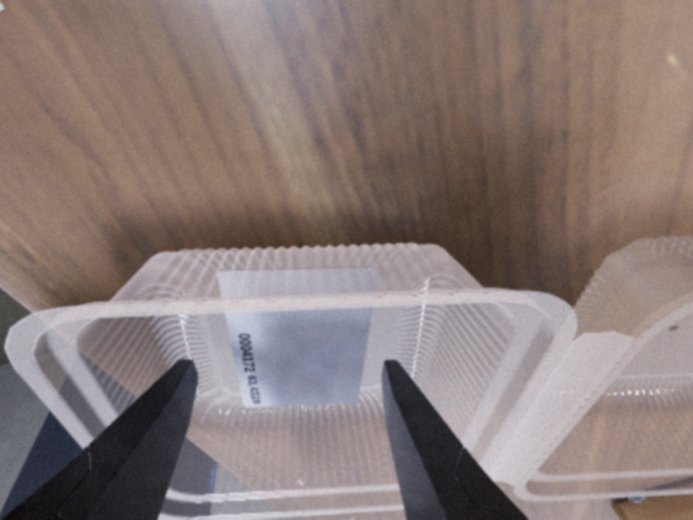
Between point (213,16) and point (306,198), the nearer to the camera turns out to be point (213,16).
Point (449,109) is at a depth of 10.9 centimeters.
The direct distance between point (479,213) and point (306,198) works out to 5.6 centimeters.
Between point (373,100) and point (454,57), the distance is 2.1 centimeters.
